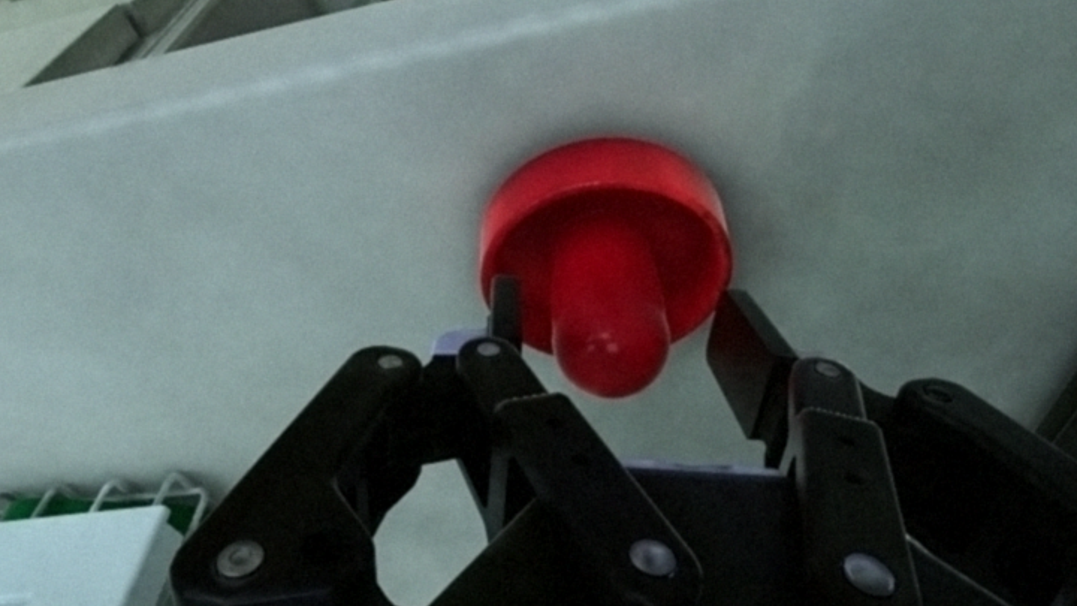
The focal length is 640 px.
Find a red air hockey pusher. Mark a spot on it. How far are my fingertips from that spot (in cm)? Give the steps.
Where the fingertips would meet: at (615, 308), depth: about 17.2 cm
Red air hockey pusher: at (600, 283), depth: about 16.6 cm
Ahead = object depth - fingertip depth = 16.6 - 17.2 = -0.6 cm
Right of the fingertips: about -0.4 cm
Down from the fingertips: about -0.6 cm
Total distance = sqrt(ahead^2 + right^2 + down^2) = sqrt((-0.6)^2 + (-0.4)^2 + (-0.6)^2) = 0.9 cm
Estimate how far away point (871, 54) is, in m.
0.157
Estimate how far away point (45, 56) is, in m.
0.308
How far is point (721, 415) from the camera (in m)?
0.271
